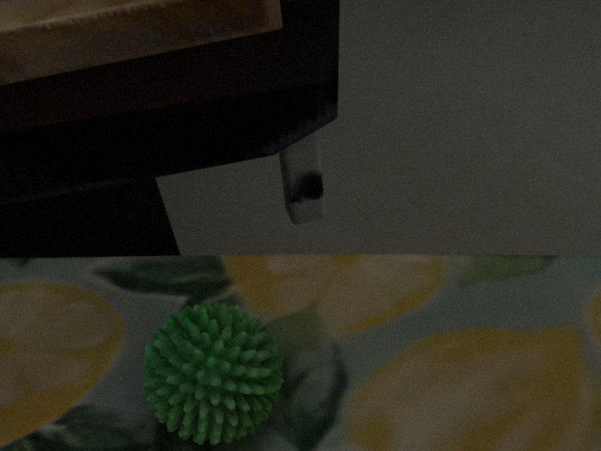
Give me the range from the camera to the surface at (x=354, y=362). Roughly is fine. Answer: 33cm
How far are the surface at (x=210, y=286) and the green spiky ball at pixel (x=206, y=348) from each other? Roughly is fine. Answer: 8cm
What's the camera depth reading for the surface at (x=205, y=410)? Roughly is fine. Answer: 29cm
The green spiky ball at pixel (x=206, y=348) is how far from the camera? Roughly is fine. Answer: 29cm
